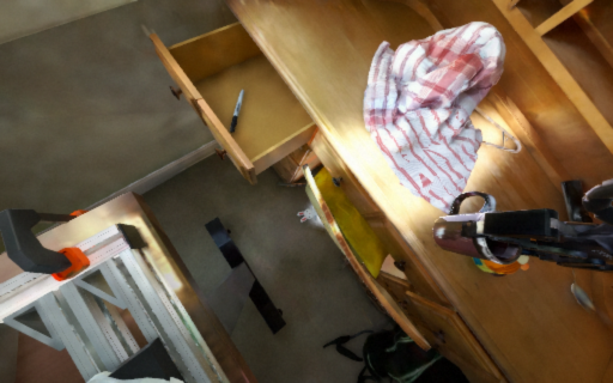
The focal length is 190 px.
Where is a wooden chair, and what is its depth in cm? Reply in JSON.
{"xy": [349, 250], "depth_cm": 30.2}
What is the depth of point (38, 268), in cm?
21.3
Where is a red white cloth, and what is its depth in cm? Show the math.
Pixel: (443, 156)
Opposite edges: (366, 89), (470, 119)
Size in the image = √((470 − 366)² + (119 − 89)²) = 108 px
True size ≈ 22.1 cm
Distance = focal length × true size ÷ size in the image = 190 × 22.1 ÷ 108 = 38.9 cm
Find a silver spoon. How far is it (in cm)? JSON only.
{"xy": [578, 296], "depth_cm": 45.3}
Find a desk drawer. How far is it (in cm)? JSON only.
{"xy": [226, 60], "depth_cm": 51.9}
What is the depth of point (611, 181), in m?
0.092
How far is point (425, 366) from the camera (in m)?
0.718
